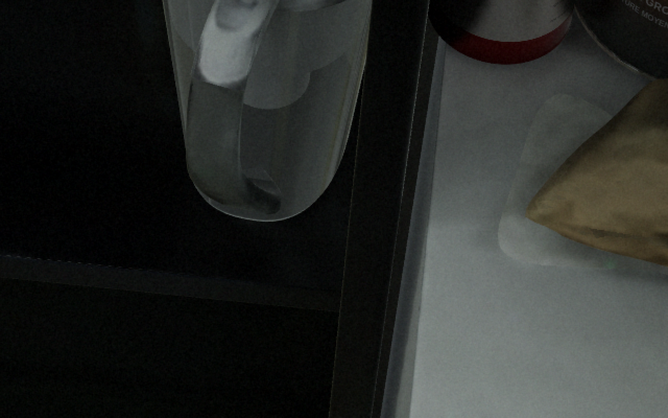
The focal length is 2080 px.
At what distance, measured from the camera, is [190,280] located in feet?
4.26

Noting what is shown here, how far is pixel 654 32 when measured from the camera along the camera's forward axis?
1.21 metres

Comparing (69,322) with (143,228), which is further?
(69,322)

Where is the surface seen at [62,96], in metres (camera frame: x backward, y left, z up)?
(-1.367, 0.179, 0.074)

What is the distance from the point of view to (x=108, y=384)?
1.98m

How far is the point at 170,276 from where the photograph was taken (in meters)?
1.30

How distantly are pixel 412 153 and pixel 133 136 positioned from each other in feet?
1.21

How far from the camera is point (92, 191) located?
4.350 feet

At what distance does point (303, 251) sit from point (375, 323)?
0.07m

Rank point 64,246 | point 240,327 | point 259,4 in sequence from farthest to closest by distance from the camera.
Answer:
point 240,327 → point 64,246 → point 259,4

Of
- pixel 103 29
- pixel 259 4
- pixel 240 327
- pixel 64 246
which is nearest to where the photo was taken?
pixel 259 4

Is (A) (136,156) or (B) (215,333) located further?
(B) (215,333)

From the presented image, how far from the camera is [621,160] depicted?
112.3 centimetres

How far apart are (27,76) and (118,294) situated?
494 mm

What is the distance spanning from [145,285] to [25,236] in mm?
81

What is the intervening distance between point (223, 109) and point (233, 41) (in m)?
0.04

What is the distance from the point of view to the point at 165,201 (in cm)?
132.4

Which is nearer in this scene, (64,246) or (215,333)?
(64,246)

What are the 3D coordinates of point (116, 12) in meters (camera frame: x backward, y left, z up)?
(-1.409, 0.147, 0.133)

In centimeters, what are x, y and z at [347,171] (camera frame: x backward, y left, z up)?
(-134.2, -0.8, 2.4)

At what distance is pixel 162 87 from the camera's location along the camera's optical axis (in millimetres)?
1375

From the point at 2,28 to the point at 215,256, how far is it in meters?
0.23

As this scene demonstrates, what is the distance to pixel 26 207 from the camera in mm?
1317
